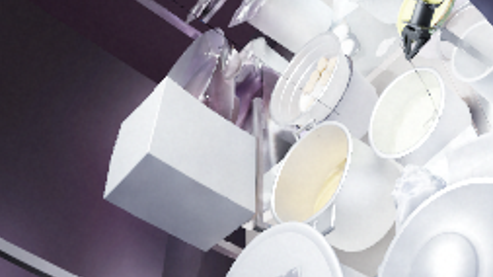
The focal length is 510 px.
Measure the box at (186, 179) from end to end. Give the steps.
True size ≈ 39.8 cm
Edges: (161, 228), (219, 115)
Size in the image = √((219 − 161)² + (228 − 115)²) = 127 px
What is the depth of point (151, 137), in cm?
131.8
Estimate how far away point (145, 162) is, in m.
1.29
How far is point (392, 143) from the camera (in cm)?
142.3
